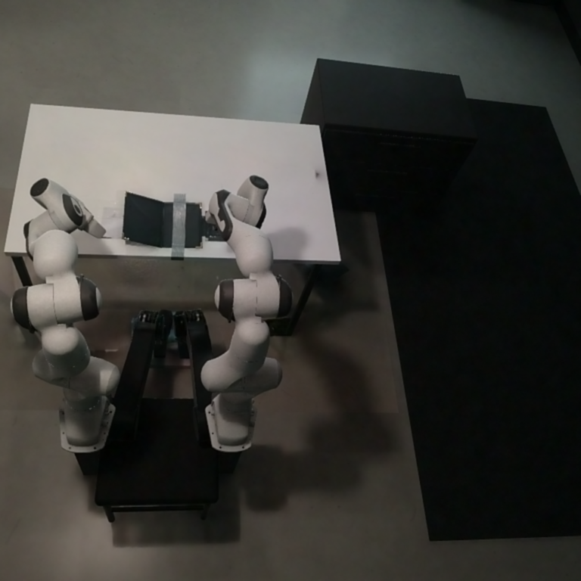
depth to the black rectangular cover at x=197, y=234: 2.40 metres.
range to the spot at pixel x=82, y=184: 2.42 metres.
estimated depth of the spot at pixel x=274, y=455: 2.75 metres.
